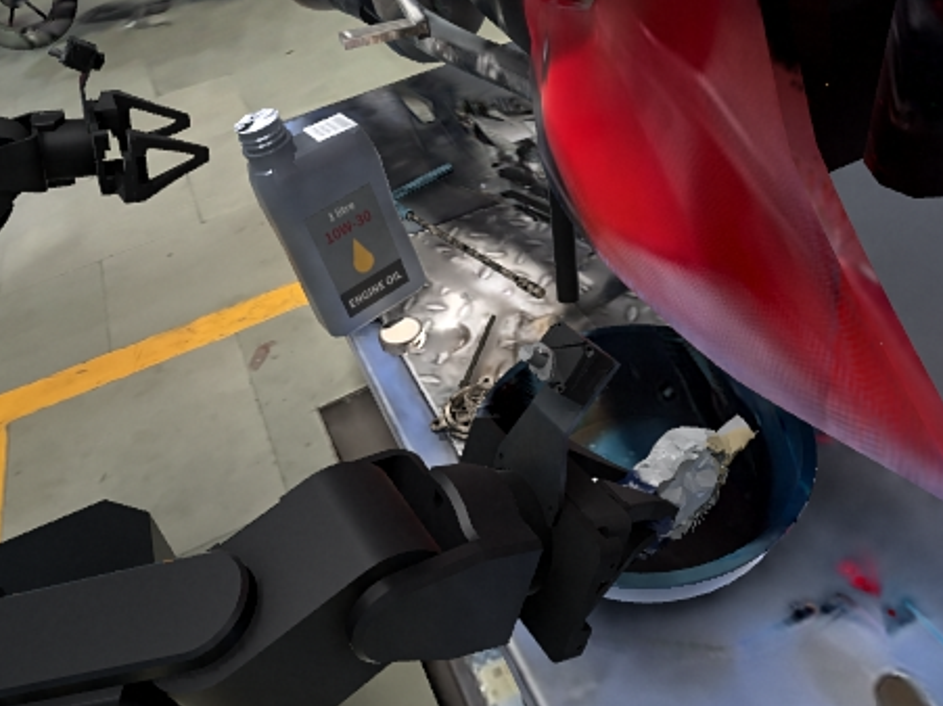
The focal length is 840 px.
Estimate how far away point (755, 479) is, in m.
0.58
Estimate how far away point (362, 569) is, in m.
0.31
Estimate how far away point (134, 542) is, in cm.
117.2
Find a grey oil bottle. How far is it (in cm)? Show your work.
Location: (335, 218)
Edges: (276, 236), (386, 181)
Apparent size = sqrt((386 - 276)^2 + (236 - 181)^2) = 123 px
Physical size: about 11.2 cm
Distance from the camera = focal length * physical size / apparent size = 840 * 11.2 / 123 = 76.5 cm
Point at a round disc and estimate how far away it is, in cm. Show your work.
Location: (408, 335)
Edges: (378, 335), (424, 335)
Apparent size = 424 - 378 = 46 px
Physical size: about 4.4 cm
Distance from the camera = focal length * physical size / apparent size = 840 * 4.4 / 46 = 80.3 cm
